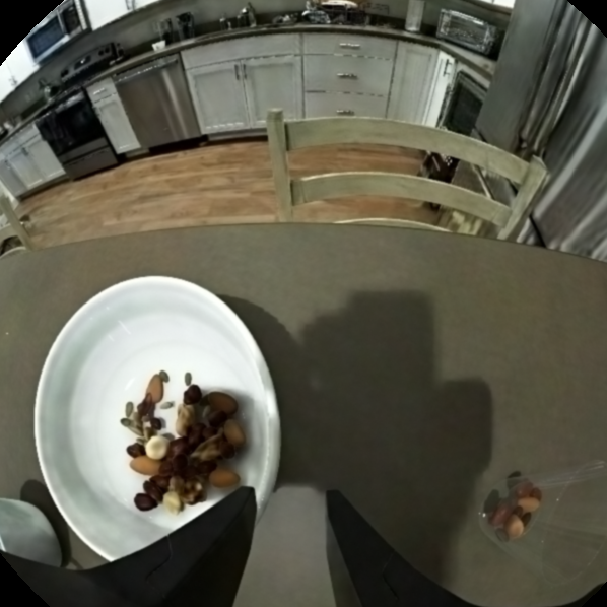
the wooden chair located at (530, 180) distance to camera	30.8 centimeters
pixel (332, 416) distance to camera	17.2 centimeters
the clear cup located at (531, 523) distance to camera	7.0 centimeters
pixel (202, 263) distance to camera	23.4 centimeters
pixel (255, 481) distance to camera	12.8 centimeters
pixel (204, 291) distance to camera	13.4 centimeters
